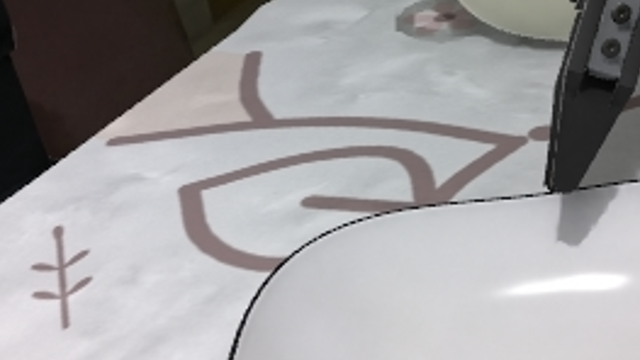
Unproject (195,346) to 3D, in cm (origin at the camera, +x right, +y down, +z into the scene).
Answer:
(-4.3, 5.8, 37.9)

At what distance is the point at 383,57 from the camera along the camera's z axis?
0.570 m

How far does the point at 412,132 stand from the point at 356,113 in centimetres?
3.8

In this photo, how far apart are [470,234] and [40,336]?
16.5cm

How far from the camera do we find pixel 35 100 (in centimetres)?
203.5

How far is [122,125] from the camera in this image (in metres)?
0.556

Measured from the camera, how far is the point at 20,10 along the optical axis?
6.621 ft

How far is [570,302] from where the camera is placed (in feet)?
1.132

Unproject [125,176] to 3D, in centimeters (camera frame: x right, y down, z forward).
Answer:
(-9.0, -0.2, 50.5)

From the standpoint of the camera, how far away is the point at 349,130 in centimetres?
50.4

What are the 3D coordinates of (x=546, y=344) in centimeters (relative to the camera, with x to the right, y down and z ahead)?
(7.0, 5.1, 33.8)

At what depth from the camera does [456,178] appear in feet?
1.469

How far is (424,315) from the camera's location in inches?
13.74

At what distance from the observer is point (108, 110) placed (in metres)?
2.199

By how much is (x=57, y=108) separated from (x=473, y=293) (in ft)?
5.977
